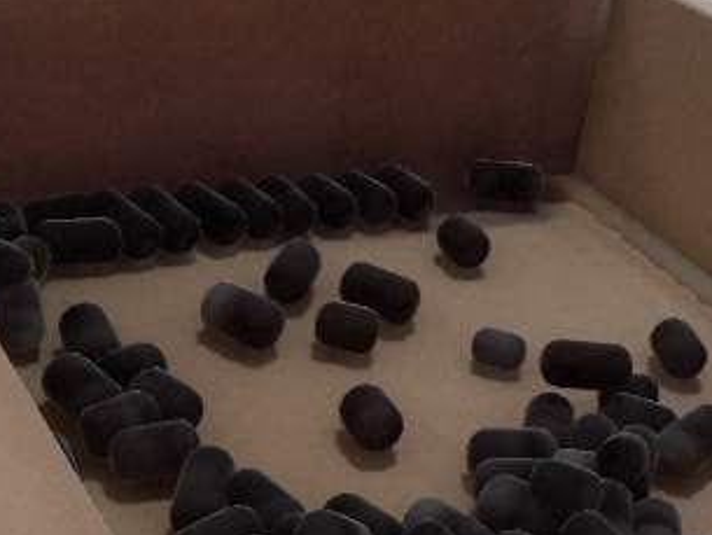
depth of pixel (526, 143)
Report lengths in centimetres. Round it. ~58 centimeters
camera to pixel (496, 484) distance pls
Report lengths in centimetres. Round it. ~36 centimeters
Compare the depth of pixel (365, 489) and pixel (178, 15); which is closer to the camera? pixel (365, 489)
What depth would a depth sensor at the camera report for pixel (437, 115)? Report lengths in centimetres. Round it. ~55 centimeters
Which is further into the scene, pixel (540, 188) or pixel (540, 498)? pixel (540, 188)
